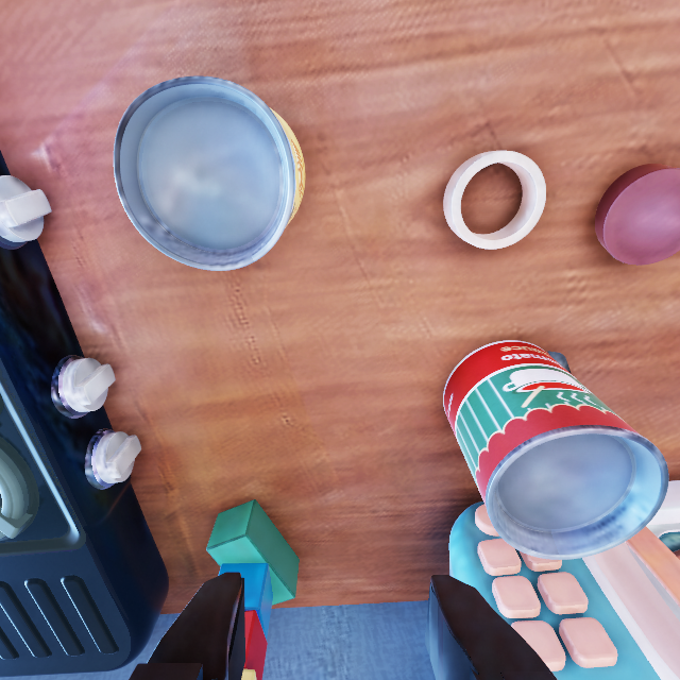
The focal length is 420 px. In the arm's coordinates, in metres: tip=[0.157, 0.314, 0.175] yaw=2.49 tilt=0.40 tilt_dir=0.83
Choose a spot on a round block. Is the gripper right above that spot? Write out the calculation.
Round block: at (668, 216)
Where the gripper would land: (338, 392)
Offset right in the picture: about 0.143 m
Offset up in the picture: about 0.101 m
Picture right, in the arm's axes = (cos(yaw), sin(yaw)) = (cos(2.49), sin(2.49)) = (-0.795, 0.606)
Picture up, in the arm's axes = (-sin(yaw), cos(yaw)) = (-0.606, -0.795)
Move = offset right * picture right + offset up * picture up = 0.143 * (-0.795, 0.606) + 0.101 * (-0.606, -0.795) = (-0.175, 0.006) m
Goal = tip + move = (0.157, 0.314) + (-0.175, 0.006) = (-0.018, 0.320) m
Length of the move = sqrt((-0.175)^2 + 0.006^2) = 0.175 m
Lined up (within 0.02 m)? 0.175 >= 0.02, so no
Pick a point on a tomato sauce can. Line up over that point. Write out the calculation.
Tomato sauce can: at (502, 425)
Where the gripper would land: (338, 392)
Offset right in the picture: about 0.067 m
Offset up in the picture: about 0.022 m, ignoring height (the point only appears below the landing spot because of the viewpoint)
Picture right, in the arm's axes = (cos(yaw), sin(yaw)) = (cos(2.49), sin(2.49)) = (-0.795, 0.606)
Picture up, in the arm's axes = (-sin(yaw), cos(yaw)) = (-0.606, -0.795)
Move = offset right * picture right + offset up * picture up = 0.067 * (-0.795, 0.606) + 0.022 * (-0.606, -0.795) = (-0.067, 0.023) m
Goal = tip + move = (0.157, 0.314) + (-0.067, 0.023) = (0.090, 0.337) m
Length of the move = sqrt((-0.067)^2 + 0.023^2) = 0.071 m
Lined up before the move (within 0.02 m)? 0.071 >= 0.02, so no
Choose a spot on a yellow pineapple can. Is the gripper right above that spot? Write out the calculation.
Yellow pineapple can: at (204, 179)
Where the gripper would land: (338, 392)
Offset right in the picture: about -0.051 m
Offset up in the picture: about 0.117 m
Picture right, in the arm's axes = (cos(yaw), sin(yaw)) = (cos(2.49), sin(2.49)) = (-0.795, 0.606)
Picture up, in the arm's axes = (-sin(yaw), cos(yaw)) = (-0.606, -0.795)
Move = offset right * picture right + offset up * picture up = -0.051 * (-0.795, 0.606) + 0.117 * (-0.606, -0.795) = (-0.030, -0.124) m
Goal = tip + move = (0.157, 0.314) + (-0.030, -0.124) = (0.127, 0.190) m
Length of the move = sqrt((-0.030)^2 + (-0.124)^2) = 0.128 m
Lined up (within 0.02 m)? 0.128 >= 0.02, so no
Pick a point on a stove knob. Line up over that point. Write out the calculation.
Stove knob: at (7, 214)
Where the gripper would land: (338, 392)
Offset right in the picture: about -0.143 m
Offset up in the picture: about 0.102 m
Picture right, in the arm's axes = (cos(yaw), sin(yaw)) = (cos(2.49), sin(2.49)) = (-0.795, 0.606)
Picture up, in the arm's axes = (-sin(yaw), cos(yaw)) = (-0.606, -0.795)
Move = offset right * picture right + offset up * picture up = -0.143 * (-0.795, 0.606) + 0.102 * (-0.606, -0.795) = (0.052, -0.168) m
Goal = tip + move = (0.157, 0.314) + (0.052, -0.168) = (0.209, 0.146) m
Length of the move = sqrt(0.052^2 + (-0.168)^2) = 0.176 m
Lined up before the move (within 0.02 m)? 0.176 >= 0.02, so no
